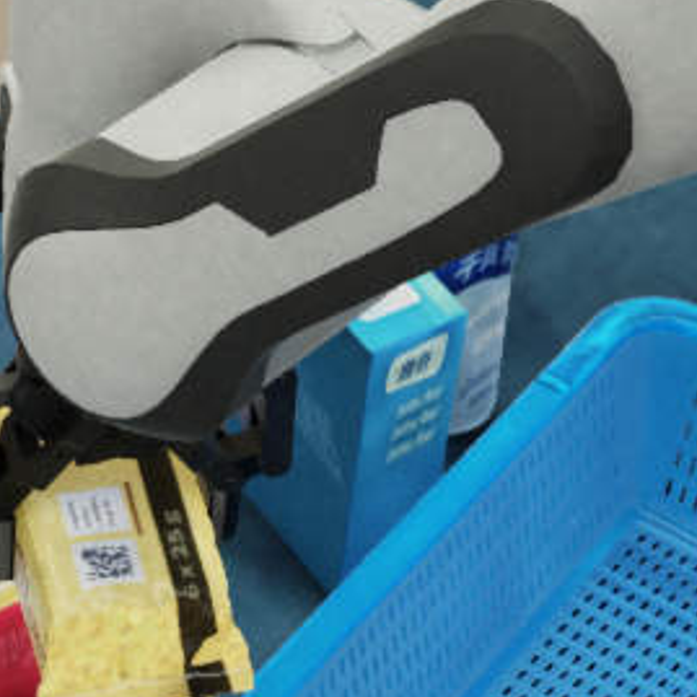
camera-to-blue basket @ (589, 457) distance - 1539 millimeters
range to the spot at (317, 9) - 1068 millimeters
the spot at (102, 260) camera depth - 1004 millimeters
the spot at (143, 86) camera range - 1099 millimeters
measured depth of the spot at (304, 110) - 943 millimeters
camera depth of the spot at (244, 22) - 1075 millimeters
